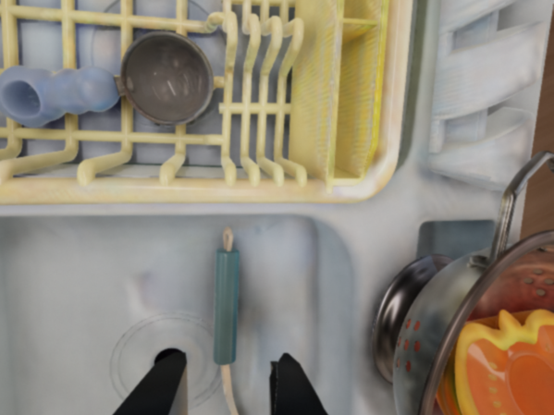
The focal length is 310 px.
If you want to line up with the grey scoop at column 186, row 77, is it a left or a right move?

left

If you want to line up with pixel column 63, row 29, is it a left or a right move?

left

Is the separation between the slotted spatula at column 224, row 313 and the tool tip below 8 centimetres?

yes

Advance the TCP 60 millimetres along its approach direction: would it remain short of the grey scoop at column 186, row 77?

no

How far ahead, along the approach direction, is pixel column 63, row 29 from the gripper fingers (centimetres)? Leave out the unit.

2.9

